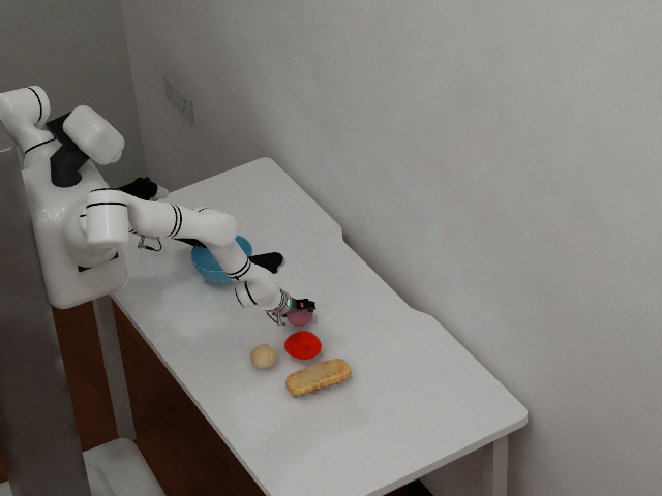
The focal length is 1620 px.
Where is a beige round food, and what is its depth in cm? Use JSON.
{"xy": [261, 354], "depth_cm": 369.3}
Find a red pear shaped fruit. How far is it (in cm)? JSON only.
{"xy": [295, 344], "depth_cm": 370.3}
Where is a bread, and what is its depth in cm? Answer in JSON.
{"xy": [301, 388], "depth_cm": 362.5}
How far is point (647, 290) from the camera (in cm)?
300.0
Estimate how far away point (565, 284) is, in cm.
325.8
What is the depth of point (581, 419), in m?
3.404
